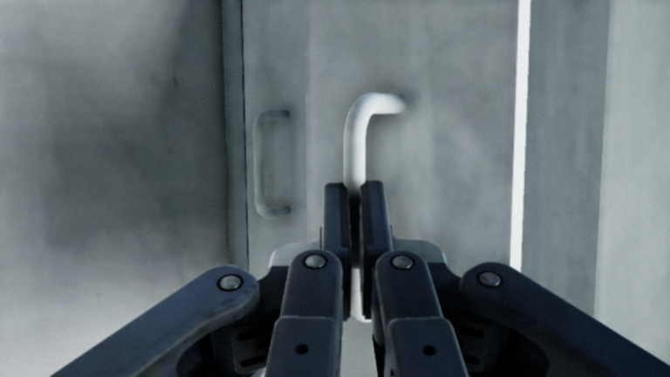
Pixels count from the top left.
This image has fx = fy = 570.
**Question:** how far is it pixel (618, 330) to pixel (55, 322)
Report lengths in m. Reply in plain English.
**Answer:** Roughly 0.30 m.

**Question:** Give the depth of pixel (189, 118) relative to the camera. Report lengths in m. Reply in plain English.
**Answer:** 0.39 m.

**Question:** what is distance of pixel (523, 332) to the camera
Report lengths in m. Reply in plain English.
**Answer:** Around 0.12 m.

**Question:** Compute the norm of the vector from pixel (98, 291) to pixel (570, 280). Report lengths in m. Reply in plain English.
**Answer:** Roughly 0.31 m in a straight line.

